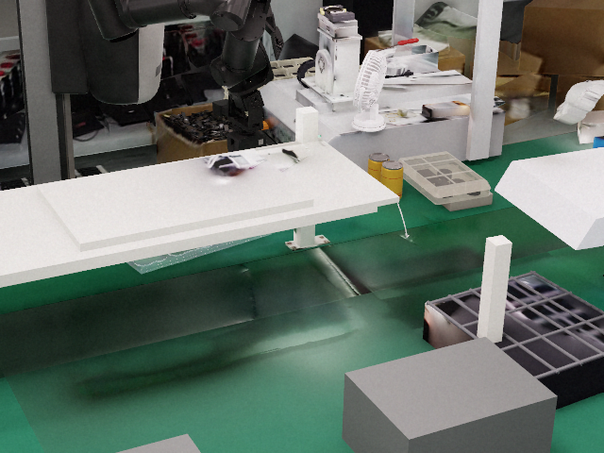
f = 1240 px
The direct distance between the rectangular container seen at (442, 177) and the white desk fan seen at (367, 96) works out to 0.3 metres.
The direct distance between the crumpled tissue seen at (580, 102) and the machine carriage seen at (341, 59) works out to 0.7 metres.
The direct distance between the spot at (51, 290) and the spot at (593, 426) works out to 1.2 metres.
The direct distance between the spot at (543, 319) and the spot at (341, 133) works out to 0.9 metres.
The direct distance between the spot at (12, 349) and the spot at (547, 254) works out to 1.3 metres.
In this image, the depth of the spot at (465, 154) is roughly 3.4 metres.
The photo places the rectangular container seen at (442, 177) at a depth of 3.2 metres.
